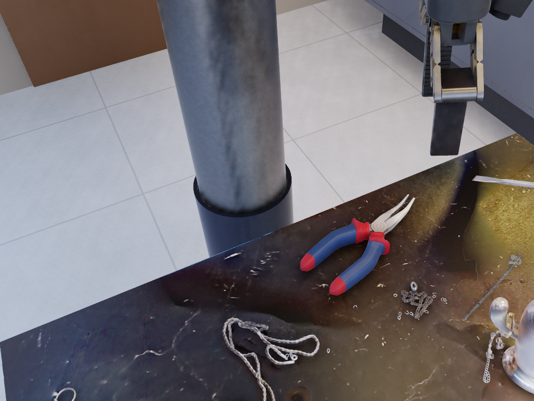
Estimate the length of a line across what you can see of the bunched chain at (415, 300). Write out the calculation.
Actual size ~ 3.0 cm
Edge pixels: (403, 290), (425, 309)
Size in the image = sqrt((425 - 403)**2 + (309 - 290)**2) = 29 px
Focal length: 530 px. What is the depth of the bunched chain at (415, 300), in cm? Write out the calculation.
Depth = focal length * actual size / size in the image = 530 * 3.0 / 29 = 54.8 cm
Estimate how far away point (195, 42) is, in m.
0.676
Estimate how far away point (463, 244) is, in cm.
58.7
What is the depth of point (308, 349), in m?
0.512
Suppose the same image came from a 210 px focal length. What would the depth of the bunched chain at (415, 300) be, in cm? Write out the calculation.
Depth = focal length * actual size / size in the image = 210 * 3.0 / 29 = 21.7 cm
